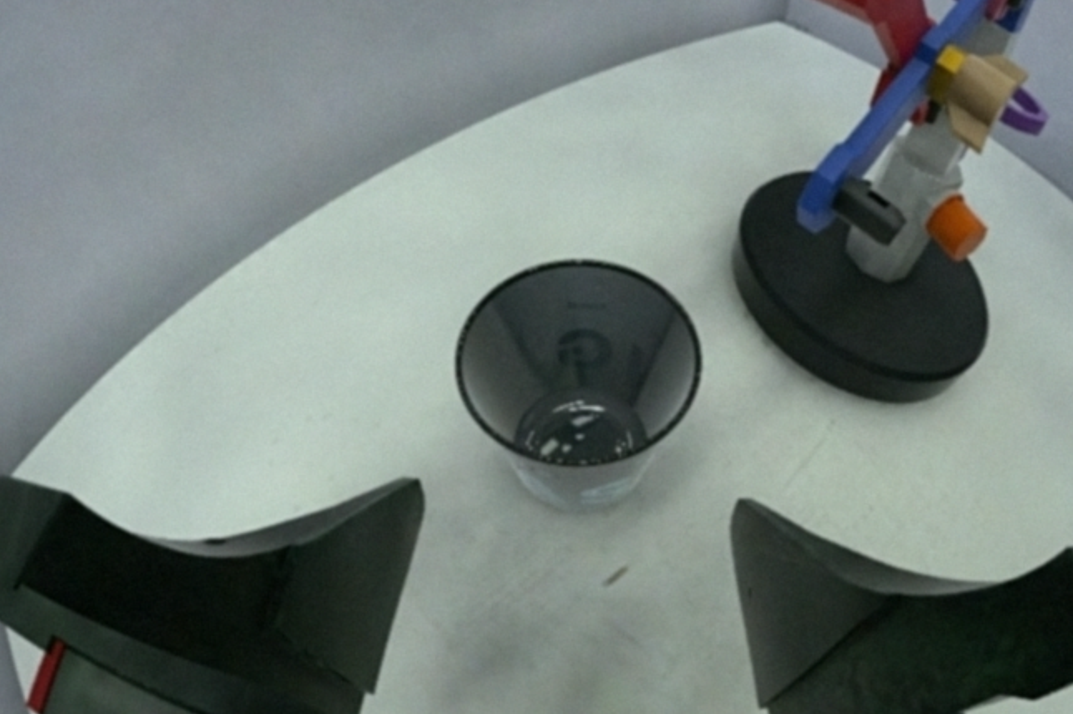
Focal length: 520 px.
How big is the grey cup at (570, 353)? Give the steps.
Physical size: about 8.9 cm
Endpoints: (510, 277), (652, 456)
Size in the image = sqrt((652 - 510)^2 + (456 - 277)^2) = 228 px
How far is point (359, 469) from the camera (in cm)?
25.7
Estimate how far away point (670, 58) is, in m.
0.503
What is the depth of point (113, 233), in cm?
25.2
